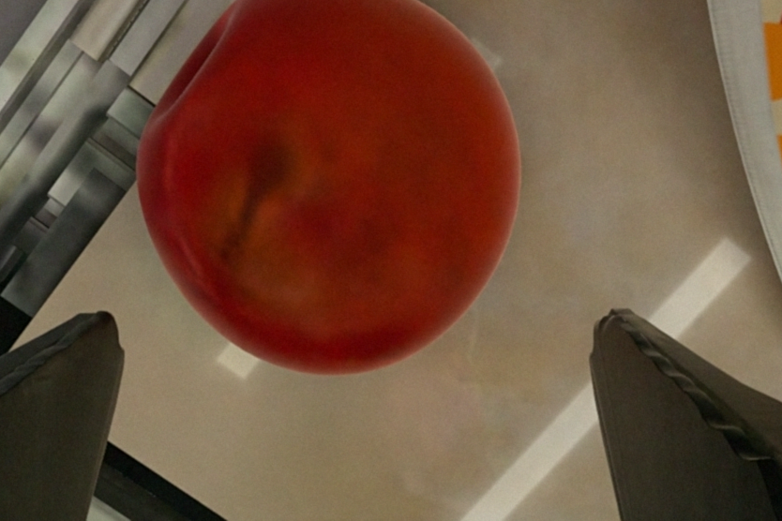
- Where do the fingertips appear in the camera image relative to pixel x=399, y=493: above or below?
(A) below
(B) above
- (B) above
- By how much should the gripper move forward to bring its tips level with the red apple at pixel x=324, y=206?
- 0.9 cm
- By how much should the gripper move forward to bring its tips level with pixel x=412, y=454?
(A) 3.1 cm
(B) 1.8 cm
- (B) 1.8 cm
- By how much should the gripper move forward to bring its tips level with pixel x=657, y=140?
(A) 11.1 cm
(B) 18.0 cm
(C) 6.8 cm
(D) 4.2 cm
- (C) 6.8 cm
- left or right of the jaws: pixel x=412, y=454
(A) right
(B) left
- (A) right
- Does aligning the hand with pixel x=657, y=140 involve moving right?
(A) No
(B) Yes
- (B) Yes
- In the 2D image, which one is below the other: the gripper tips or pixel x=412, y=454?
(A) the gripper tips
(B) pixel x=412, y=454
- (B) pixel x=412, y=454
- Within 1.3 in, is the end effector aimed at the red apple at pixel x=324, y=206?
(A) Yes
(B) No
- (A) Yes
